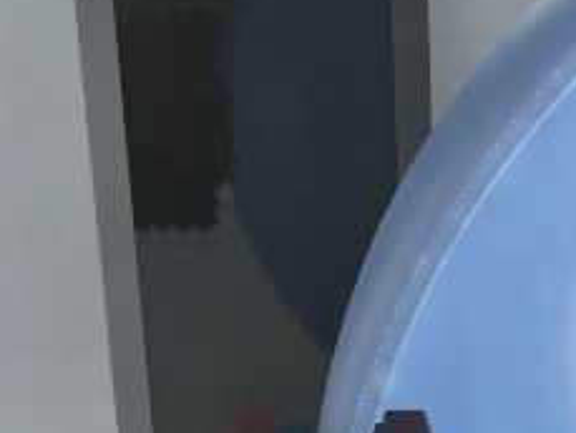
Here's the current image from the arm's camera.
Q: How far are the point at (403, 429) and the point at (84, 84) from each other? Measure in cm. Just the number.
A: 10
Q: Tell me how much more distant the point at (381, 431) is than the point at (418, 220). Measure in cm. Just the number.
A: 2
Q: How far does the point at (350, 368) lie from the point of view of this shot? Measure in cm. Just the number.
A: 13
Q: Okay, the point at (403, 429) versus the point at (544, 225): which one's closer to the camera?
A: point at (403, 429)
